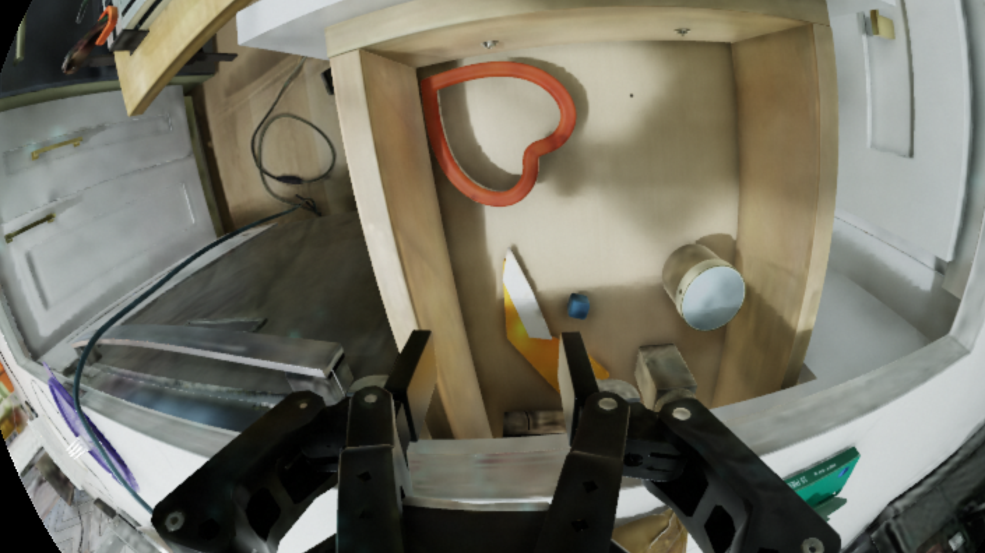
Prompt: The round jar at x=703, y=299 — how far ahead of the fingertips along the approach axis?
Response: Around 116 mm forward.

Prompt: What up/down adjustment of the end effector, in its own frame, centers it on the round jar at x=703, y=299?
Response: It's 36 mm down in the gripper's frame.

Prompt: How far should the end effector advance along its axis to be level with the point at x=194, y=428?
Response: About 19 mm, forward only.

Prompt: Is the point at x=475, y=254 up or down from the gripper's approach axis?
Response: Move the gripper down.

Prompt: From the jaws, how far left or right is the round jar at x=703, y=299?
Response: 146 mm to the right.

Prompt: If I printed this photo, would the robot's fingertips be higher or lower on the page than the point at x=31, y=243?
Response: In the photo, the robot's fingertips appear lower than the point at x=31, y=243.

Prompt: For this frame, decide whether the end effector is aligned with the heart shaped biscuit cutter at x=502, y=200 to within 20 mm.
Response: Nope.

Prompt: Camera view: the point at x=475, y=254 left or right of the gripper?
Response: Left, I think.

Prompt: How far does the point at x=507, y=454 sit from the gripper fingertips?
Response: I'd put it at 77 mm.

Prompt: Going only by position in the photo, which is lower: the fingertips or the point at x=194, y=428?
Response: In the photo, the point at x=194, y=428 appears lower than the fingertips.

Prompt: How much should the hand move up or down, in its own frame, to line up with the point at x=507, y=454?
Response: Move the gripper 76 mm down.

